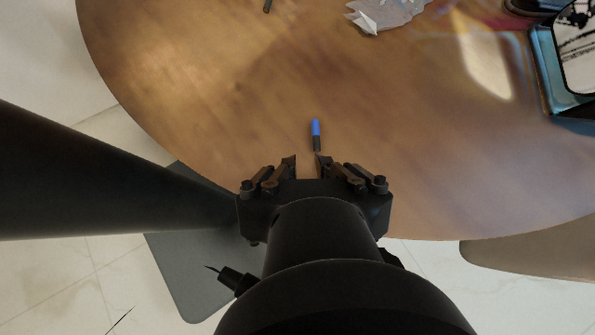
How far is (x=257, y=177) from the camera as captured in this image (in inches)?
5.36

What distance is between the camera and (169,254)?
0.750m

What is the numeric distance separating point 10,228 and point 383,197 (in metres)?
0.310

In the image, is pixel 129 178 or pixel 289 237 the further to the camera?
pixel 129 178

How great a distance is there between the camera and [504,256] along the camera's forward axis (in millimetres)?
485

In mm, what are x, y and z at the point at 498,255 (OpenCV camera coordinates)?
(475, 207, 496)

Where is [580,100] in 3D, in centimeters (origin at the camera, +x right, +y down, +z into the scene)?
(37.6, -8.9, 27.9)

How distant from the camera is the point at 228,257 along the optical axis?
2.446 feet

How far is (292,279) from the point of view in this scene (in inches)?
1.75

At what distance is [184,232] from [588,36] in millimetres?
1006

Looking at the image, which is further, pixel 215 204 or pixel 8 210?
pixel 215 204

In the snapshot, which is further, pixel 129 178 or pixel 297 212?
pixel 129 178

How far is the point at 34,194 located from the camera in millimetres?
184

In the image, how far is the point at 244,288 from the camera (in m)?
0.074

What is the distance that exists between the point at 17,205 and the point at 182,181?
25.0cm

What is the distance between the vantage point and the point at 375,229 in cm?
11.5

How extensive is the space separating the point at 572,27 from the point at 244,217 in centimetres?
46.4

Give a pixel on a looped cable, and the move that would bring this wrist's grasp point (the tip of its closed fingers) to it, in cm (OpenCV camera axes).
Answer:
[532,15], offset (35.5, -22.3, 8.9)
